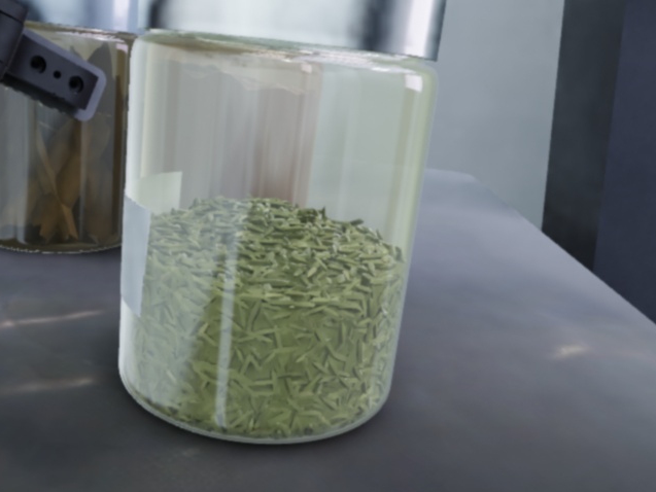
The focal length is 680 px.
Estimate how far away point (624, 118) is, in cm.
47.5
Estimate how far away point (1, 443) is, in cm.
16.1
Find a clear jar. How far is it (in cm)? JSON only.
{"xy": [249, 135], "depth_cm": 14.7}
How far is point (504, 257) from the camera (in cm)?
38.8
